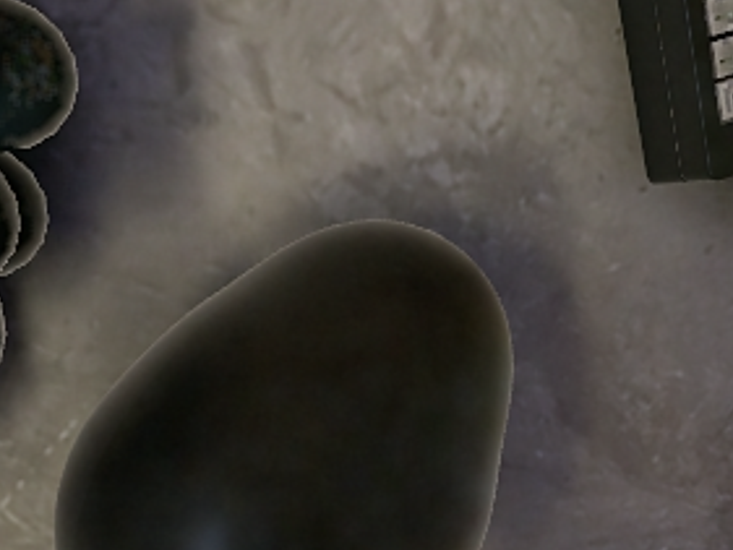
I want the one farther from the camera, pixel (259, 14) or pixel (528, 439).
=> pixel (528, 439)
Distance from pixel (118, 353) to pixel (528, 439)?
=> 81 mm
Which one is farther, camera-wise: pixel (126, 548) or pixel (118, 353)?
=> pixel (118, 353)
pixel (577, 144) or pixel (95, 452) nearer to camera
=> pixel (95, 452)
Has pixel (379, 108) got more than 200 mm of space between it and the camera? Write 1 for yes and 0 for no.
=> 0
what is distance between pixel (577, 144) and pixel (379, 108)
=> 39 mm
